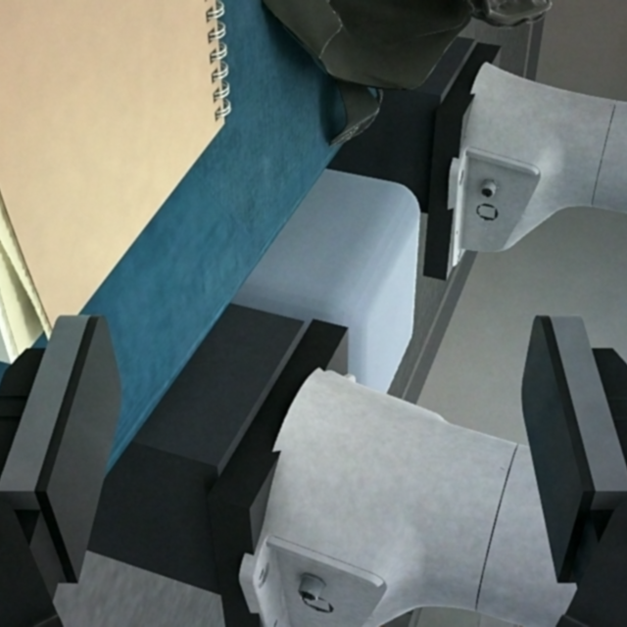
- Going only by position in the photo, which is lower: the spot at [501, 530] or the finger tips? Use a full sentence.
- The spot at [501, 530] is lower in the photo.
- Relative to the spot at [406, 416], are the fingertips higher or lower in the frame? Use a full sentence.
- In the frame, the fingertips appear higher than the spot at [406, 416].
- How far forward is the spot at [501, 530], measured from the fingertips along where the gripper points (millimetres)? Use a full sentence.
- For the fingertips to be even with the spot at [501, 530], the arm must advance 208 millimetres.
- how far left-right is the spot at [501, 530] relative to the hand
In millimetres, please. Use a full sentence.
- Taken left-right from the claw, the spot at [501, 530] is located 98 millimetres right.
